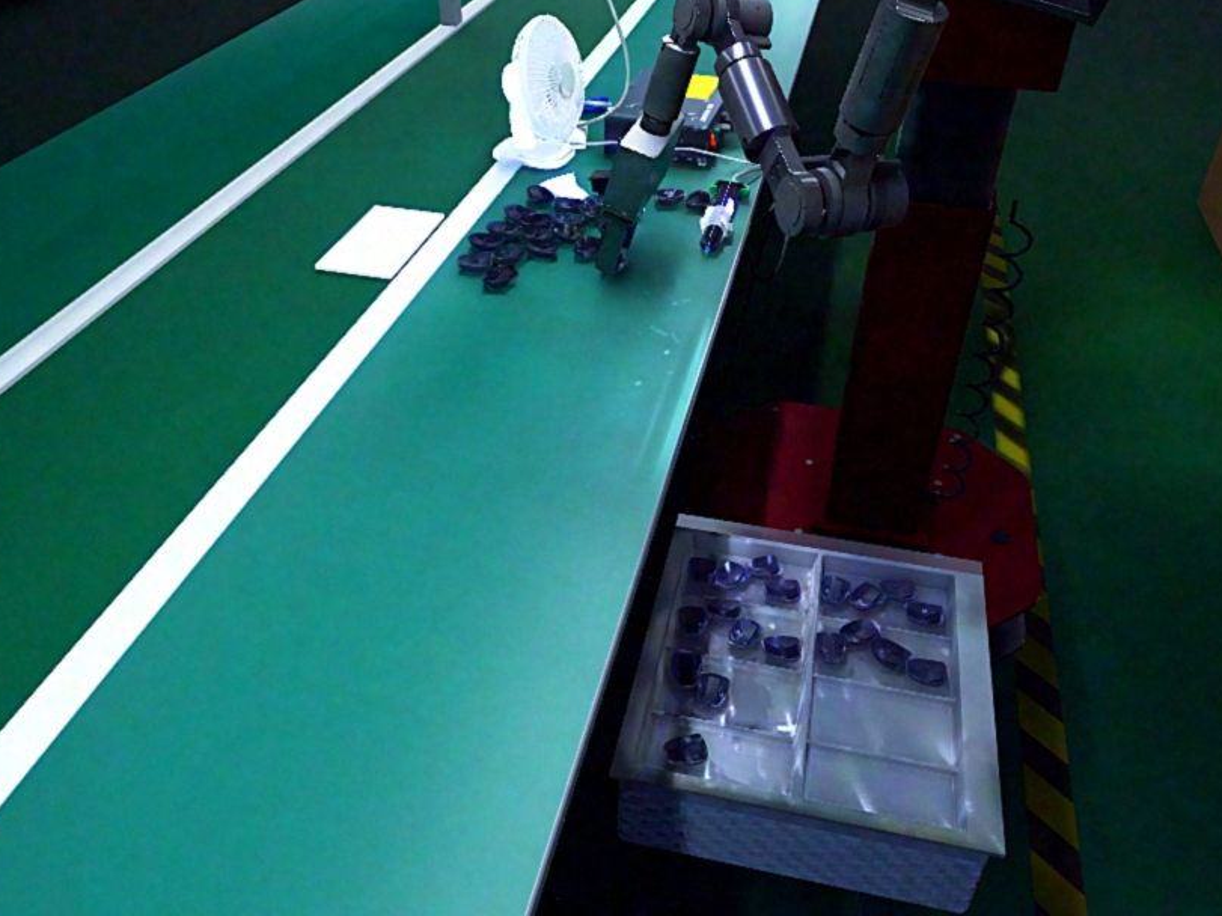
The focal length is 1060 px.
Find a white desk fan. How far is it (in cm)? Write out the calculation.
Location: (547, 106)
Edge pixels: (533, 167), (551, 16)
Size in pixels = sqrt((551 - 533)**2 + (167 - 16)**2) = 152 px
Real size ~ 21.1 cm
Distance = focal length * real size / size in pixels = 1060 * 21.1 / 152 = 147.1 cm
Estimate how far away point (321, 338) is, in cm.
120.2
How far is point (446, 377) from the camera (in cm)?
113.3
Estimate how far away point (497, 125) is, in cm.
174.5
